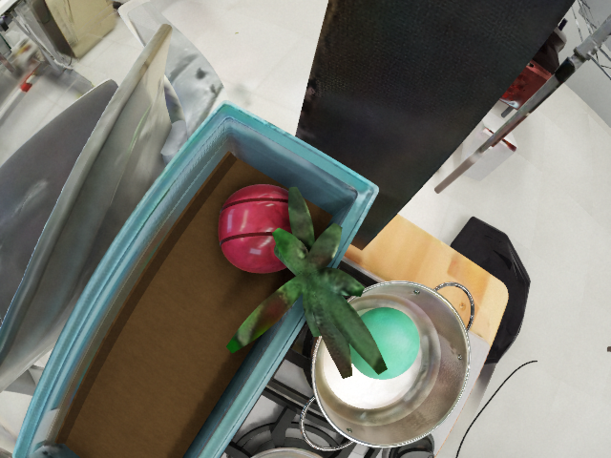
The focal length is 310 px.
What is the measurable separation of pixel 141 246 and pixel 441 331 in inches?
9.57

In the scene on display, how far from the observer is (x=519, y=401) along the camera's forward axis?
0.823m

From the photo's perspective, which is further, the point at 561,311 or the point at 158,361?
the point at 561,311

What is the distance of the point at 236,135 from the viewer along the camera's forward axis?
0.179 m

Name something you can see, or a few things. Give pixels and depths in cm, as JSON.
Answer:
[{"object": "radish", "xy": [259, 224], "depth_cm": 15.5}]

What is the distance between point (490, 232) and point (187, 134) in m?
0.944

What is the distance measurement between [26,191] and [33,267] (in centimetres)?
56.1

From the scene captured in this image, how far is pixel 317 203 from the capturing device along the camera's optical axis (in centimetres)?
19.9

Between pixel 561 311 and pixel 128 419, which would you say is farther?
pixel 561 311

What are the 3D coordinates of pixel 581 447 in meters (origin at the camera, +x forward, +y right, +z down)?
(0.764, 1.251, 0.992)

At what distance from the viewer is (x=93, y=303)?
0.425 ft

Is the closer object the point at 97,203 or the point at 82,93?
the point at 97,203

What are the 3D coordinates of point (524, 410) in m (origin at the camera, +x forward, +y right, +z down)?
(0.813, 0.802, 0.665)

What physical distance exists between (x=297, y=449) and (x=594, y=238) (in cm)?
161.7

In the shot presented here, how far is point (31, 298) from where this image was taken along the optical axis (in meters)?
0.074

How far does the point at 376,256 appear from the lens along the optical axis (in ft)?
1.072

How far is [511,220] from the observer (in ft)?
3.315

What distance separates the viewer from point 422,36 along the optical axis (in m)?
0.093
